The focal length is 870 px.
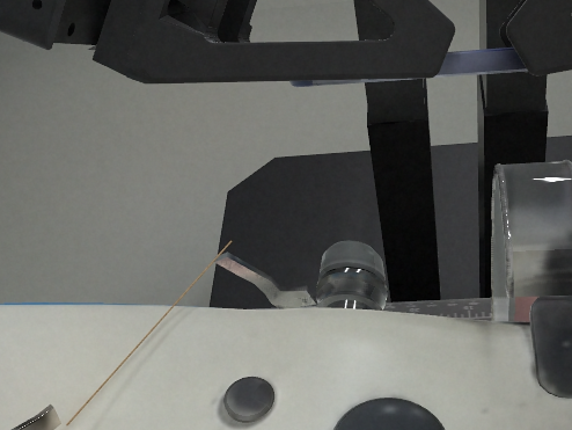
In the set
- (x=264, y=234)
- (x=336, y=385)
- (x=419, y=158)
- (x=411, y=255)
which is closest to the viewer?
(x=336, y=385)

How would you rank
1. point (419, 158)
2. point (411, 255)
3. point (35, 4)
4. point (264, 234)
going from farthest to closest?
point (264, 234) > point (411, 255) > point (419, 158) > point (35, 4)

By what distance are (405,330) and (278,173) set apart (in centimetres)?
106.7

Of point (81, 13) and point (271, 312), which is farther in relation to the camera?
point (81, 13)

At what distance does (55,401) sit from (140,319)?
2.1 cm

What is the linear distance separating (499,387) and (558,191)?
0.03m

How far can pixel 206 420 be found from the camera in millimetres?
139

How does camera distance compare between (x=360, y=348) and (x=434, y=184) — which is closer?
(x=360, y=348)

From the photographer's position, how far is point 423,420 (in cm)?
13.1

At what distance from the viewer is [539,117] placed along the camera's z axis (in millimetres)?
700

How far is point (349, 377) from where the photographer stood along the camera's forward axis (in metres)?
0.14

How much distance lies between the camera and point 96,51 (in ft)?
0.73

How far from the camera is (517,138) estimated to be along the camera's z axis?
2.354 ft

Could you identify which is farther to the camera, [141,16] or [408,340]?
[141,16]

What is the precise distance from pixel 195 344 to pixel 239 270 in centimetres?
2.3

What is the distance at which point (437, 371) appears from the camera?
5.39 inches

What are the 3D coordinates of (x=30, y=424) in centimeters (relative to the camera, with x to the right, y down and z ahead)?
(-3.9, 3.2, 13.2)

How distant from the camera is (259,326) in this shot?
5.92 inches

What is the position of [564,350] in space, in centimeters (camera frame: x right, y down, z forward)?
(4.3, 2.1, 13.5)

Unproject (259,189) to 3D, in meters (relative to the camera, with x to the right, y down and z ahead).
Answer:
(-0.036, -0.035, 1.191)

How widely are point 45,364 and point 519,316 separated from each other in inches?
4.23

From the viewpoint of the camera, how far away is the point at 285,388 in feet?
0.46

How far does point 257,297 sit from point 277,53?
0.85 m
